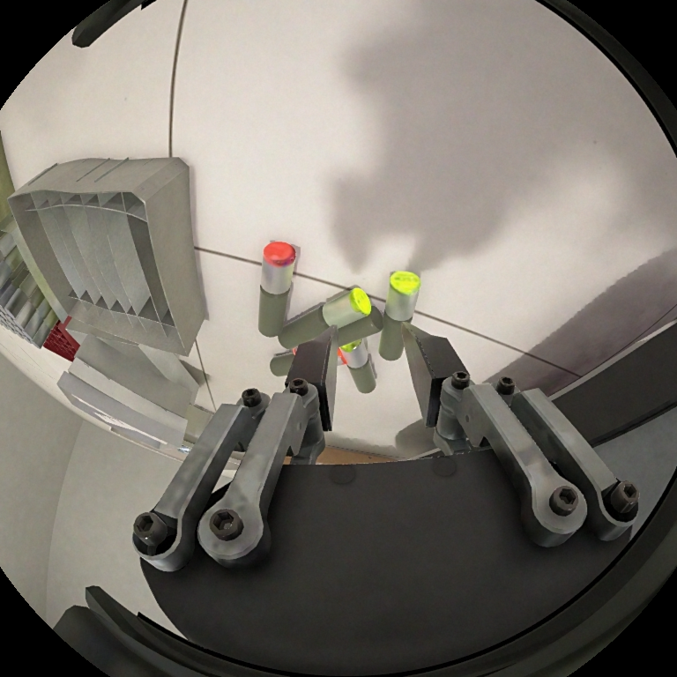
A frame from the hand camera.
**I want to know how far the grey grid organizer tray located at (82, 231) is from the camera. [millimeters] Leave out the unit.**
127

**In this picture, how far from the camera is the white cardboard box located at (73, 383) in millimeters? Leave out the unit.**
200

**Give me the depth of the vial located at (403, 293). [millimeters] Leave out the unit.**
159

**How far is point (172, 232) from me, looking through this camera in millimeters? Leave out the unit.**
131

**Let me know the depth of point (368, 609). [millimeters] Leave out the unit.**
26

